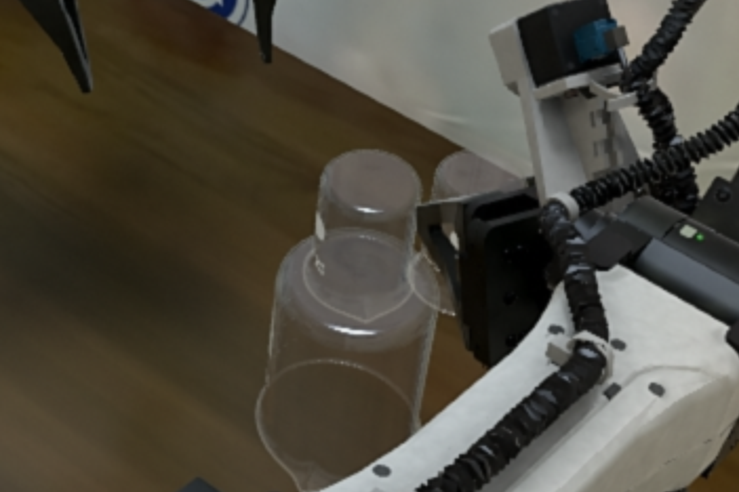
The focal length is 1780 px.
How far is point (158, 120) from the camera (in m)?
1.216
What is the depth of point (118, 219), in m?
1.147
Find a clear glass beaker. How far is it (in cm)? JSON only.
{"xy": [350, 192], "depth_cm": 88.8}
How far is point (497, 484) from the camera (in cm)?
47.2
